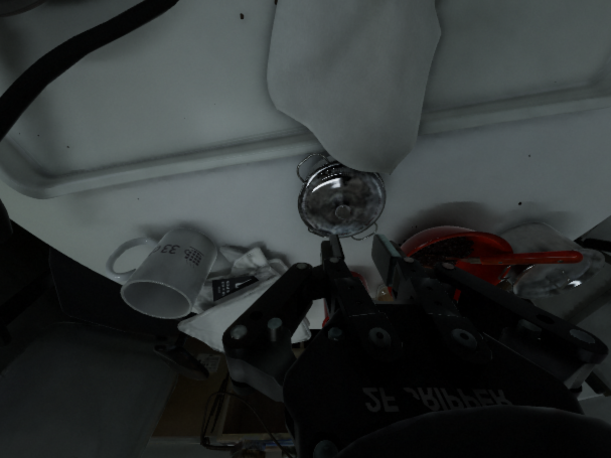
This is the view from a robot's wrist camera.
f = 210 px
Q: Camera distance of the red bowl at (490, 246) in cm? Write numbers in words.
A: twenty-nine centimetres
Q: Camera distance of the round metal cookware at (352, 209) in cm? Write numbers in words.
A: twenty-four centimetres
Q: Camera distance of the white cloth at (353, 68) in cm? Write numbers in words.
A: sixteen centimetres
